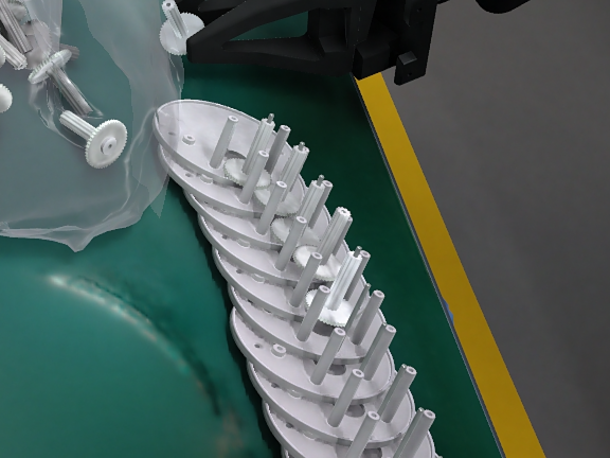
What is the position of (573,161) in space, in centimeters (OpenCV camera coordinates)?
(47.5, -11.9, 239.5)

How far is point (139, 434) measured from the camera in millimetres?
447

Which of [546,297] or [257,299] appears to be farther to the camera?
[546,297]

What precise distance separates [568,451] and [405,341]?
4.279 ft

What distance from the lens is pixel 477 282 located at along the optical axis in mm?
1981

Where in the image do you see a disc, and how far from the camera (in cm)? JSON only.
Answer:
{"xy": [234, 224], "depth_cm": 53.6}

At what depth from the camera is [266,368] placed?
0.482 meters

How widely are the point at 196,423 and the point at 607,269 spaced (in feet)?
5.880

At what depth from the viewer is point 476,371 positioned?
1823 millimetres

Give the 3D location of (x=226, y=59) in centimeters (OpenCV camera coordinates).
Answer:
(-3.5, -7.6, 60.6)

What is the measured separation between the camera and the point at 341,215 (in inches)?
20.26

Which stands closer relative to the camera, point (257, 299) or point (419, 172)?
point (257, 299)

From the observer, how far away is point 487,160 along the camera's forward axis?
2259 mm

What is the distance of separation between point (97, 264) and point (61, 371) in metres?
0.058

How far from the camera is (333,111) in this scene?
0.652m

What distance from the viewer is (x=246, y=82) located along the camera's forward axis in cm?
63.6

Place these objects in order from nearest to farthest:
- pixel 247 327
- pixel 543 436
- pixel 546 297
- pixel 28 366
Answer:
pixel 28 366
pixel 247 327
pixel 543 436
pixel 546 297

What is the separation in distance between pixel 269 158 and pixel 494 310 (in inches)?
56.06
